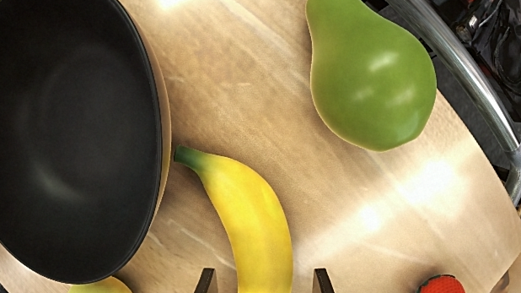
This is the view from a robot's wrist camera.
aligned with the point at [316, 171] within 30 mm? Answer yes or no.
no

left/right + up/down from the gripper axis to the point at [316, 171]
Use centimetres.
It's 3.3 cm right and 6.5 cm up.

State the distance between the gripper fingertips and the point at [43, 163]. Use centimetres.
Approximately 18.4 cm.

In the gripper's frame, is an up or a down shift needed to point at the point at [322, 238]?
It's up.

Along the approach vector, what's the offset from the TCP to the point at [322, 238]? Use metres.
I'd say 0.019 m.

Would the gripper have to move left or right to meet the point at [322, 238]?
I'd say right.

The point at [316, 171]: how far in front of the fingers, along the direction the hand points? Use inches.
Looks like 0.8 in.

